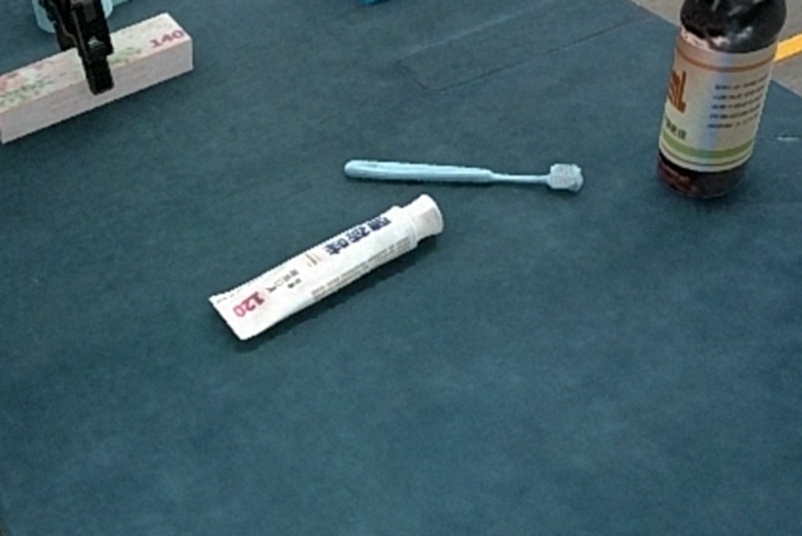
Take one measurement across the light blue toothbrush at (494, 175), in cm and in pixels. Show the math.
Physical size ≈ 18.7 cm
Edges: (345, 173), (582, 177)
Apparent size = √((582 − 345)² + (177 − 173)²) = 237 px
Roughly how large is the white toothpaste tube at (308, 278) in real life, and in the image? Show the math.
Physical size ≈ 15.6 cm
Edges: (225, 320), (415, 226)
Apparent size = √((415 − 225)² + (320 − 226)²) = 212 px
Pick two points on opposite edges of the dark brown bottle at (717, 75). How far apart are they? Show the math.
Physical size ≈ 6.4 cm
Edges: (672, 68), (767, 84)
Apparent size = √((767 − 672)² + (84 − 68)²) = 96 px
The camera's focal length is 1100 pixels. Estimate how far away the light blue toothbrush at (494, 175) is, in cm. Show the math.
Depth = focal length × physical size / apparent size = 1100 × 18.7 / 237 = 86.8 cm
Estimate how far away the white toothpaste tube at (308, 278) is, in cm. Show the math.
Depth = focal length × physical size / apparent size = 1100 × 15.6 / 212 = 80.9 cm
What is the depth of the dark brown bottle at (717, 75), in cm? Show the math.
Depth = focal length × physical size / apparent size = 1100 × 6.4 / 96 = 73.3 cm
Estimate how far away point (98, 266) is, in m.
0.871
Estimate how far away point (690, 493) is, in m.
0.658
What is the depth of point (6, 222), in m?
0.925
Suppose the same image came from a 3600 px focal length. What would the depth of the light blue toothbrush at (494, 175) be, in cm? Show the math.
Depth = focal length × physical size / apparent size = 3600 × 18.7 / 237 = 284.1 cm
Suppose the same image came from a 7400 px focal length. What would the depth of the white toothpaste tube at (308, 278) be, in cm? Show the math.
Depth = focal length × physical size / apparent size = 7400 × 15.6 / 212 = 544.5 cm
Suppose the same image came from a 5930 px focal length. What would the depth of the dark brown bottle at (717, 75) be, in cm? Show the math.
Depth = focal length × physical size / apparent size = 5930 × 6.4 / 96 = 395.3 cm
